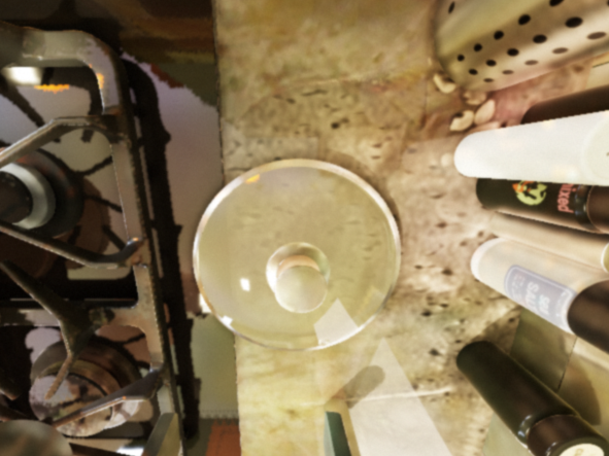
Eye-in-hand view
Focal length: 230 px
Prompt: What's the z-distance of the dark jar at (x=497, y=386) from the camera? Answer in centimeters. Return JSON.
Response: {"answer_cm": 23.5}

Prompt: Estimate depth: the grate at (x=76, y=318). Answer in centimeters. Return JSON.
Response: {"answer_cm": 17.2}

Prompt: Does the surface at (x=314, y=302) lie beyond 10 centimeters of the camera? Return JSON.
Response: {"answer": true}

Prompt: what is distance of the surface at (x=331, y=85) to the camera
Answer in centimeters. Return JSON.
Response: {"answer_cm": 19.1}

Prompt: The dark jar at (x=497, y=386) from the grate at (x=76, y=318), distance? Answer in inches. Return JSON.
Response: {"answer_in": 14.7}

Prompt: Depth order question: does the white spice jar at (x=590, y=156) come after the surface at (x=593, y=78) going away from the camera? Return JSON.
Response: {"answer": false}

